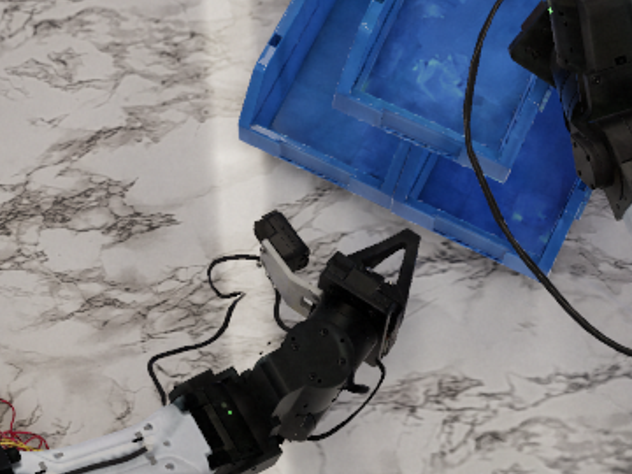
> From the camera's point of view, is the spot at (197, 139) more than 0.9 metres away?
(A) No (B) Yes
(B) Yes
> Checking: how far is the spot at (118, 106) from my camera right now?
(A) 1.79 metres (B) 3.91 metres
(A) 1.79 metres
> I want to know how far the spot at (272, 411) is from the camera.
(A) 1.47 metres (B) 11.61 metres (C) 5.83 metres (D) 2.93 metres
(A) 1.47 metres
